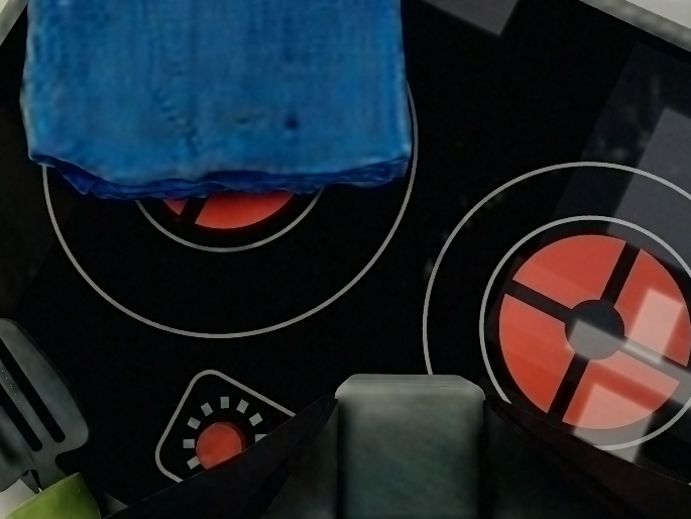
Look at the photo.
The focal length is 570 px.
With respect to the gripper, is the spatula near <56, 391> located on the left or on the right? left
What is the forward (approach-axis) distance from the jaw tips to the spatula near <56, 391>? (Unit: cm) Number only. 3.5
